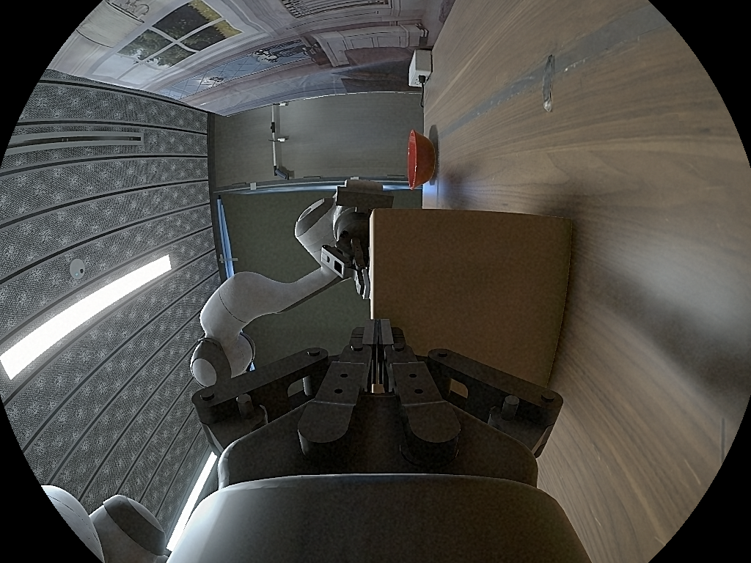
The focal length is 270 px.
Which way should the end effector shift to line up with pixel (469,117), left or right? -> Should be right.
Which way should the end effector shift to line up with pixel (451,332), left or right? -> Should be right.
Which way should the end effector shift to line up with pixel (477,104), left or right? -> Should be right.
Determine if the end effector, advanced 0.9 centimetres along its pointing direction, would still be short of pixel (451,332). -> Yep
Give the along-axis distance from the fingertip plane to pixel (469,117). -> Approximately 26.8 centimetres.
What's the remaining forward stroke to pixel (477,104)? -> I'd say 22.5 centimetres.
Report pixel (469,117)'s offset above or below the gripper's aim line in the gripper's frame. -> The gripper should go 24.6 centimetres up.
